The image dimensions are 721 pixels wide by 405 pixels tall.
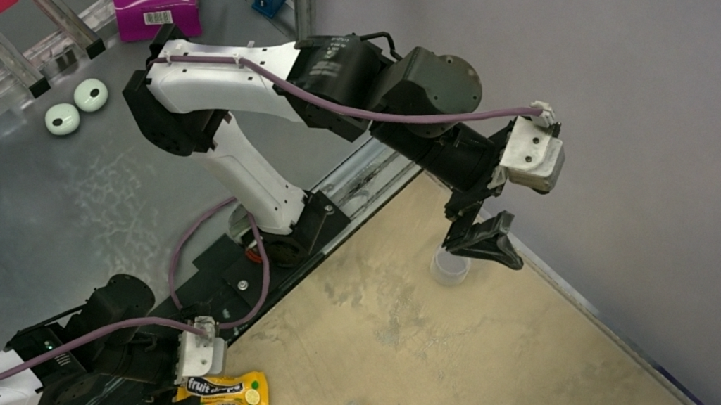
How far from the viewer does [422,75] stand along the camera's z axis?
691 mm

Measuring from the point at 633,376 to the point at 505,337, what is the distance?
7.41 inches

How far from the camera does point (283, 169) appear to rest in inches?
51.11

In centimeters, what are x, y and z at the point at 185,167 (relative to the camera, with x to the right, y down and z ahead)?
(-27.1, -5.4, 129.1)

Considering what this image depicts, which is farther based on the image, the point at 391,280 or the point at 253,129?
the point at 253,129

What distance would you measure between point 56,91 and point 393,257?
604 mm

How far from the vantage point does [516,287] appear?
4.065ft

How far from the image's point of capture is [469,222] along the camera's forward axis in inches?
31.41

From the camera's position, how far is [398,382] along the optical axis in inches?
46.17

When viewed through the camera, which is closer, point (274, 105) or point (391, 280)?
point (274, 105)

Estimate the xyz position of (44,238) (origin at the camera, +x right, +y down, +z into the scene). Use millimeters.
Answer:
(-468, 53, 1234)

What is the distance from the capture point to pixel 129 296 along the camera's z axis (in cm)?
91.6

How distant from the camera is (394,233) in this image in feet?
4.153

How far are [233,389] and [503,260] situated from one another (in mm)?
470

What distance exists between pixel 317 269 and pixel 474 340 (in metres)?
0.252

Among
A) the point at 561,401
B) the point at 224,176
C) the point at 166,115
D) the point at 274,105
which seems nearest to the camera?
the point at 274,105

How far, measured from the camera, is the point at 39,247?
48.34 inches
